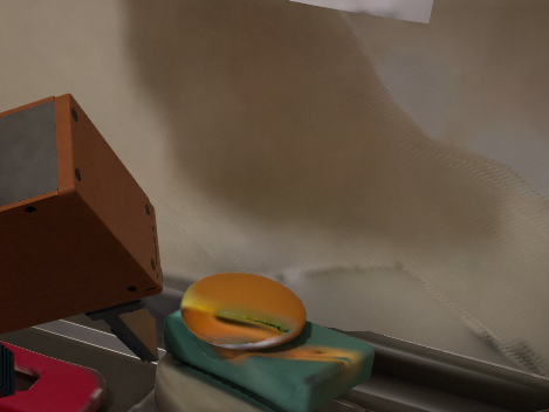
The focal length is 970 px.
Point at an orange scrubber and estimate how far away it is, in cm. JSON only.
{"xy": [278, 313], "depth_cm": 58.7}
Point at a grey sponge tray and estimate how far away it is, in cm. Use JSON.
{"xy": [144, 407], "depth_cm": 65.9}
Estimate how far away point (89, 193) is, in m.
0.347
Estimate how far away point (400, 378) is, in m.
0.674
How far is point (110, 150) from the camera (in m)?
0.385
